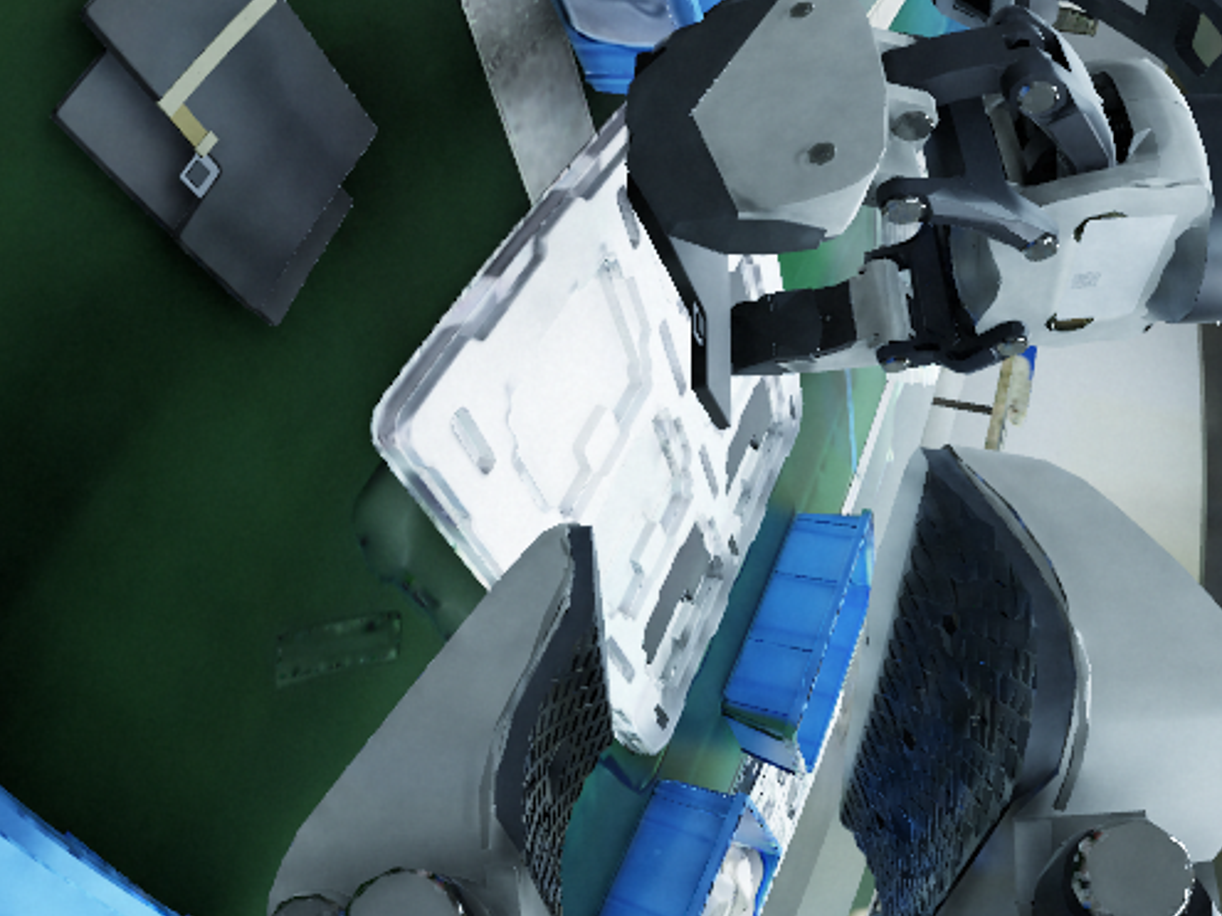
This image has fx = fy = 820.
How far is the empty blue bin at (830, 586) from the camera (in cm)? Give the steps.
Physical size ≈ 21.9 cm
Edges: (759, 760), (847, 513)
Size in pixels = √((847 - 759)² + (760 - 513)²) = 262 px
Distance from the camera = focal length · physical size / size in pixels = 820 · 21.9 / 262 = 68.5 cm
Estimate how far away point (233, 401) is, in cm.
18.3
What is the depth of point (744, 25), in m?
0.151
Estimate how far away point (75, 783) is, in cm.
14.4
